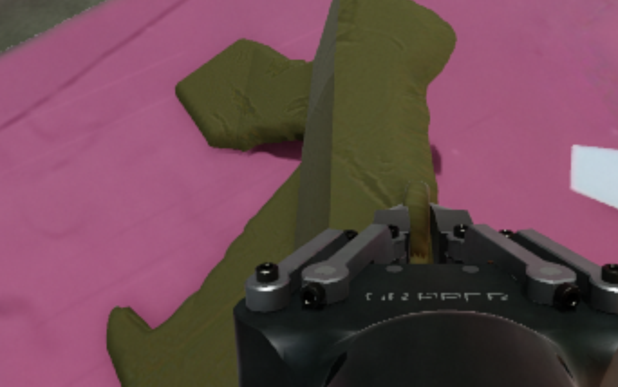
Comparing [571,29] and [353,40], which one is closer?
[353,40]

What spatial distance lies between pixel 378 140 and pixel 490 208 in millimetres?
109

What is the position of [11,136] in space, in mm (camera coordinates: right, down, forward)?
(-217, -43, 430)

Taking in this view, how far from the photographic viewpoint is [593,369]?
0.101 meters

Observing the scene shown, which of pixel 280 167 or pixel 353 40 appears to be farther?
pixel 280 167

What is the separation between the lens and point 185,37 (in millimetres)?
453

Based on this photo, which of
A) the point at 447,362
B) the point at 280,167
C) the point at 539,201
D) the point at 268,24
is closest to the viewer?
the point at 447,362

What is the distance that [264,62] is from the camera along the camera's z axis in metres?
0.393

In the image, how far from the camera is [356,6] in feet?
0.985

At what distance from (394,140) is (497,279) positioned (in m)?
0.128

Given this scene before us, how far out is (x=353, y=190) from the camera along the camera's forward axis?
247mm

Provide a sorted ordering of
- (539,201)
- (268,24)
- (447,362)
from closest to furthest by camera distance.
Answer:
(447,362) < (539,201) < (268,24)

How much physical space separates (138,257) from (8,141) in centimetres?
15.6

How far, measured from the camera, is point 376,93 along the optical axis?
10.52 inches

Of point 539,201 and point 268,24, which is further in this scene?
point 268,24

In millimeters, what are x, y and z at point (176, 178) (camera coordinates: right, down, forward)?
(-88, -11, 382)

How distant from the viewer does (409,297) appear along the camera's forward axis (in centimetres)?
12.6

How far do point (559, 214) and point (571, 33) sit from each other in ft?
0.508

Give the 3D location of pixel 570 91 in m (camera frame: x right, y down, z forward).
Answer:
(0.181, -0.071, 0.352)

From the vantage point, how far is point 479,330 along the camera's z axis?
0.284 ft

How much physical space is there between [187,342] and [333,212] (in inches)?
4.55

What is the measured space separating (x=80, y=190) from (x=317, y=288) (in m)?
0.313

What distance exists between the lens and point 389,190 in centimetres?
23.7
